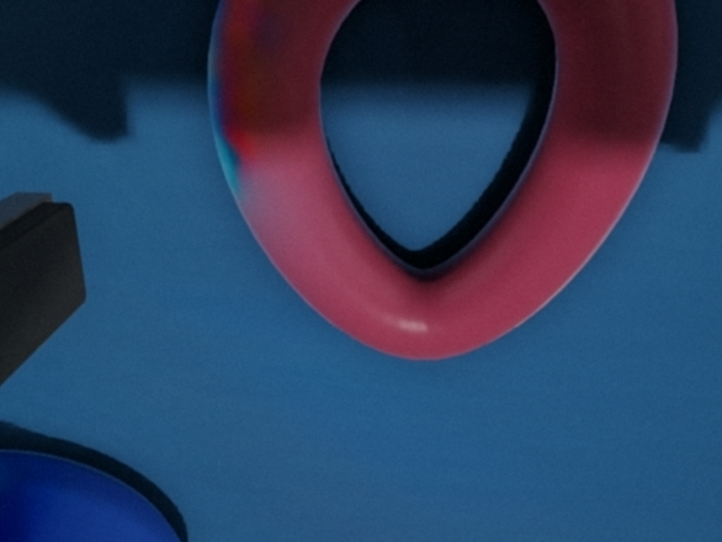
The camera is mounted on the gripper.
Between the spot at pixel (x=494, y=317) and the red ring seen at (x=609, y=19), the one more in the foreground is the red ring seen at (x=609, y=19).
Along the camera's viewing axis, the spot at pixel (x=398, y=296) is 11.9 centimetres out.
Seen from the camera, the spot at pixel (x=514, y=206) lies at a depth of 10.9 centimetres.
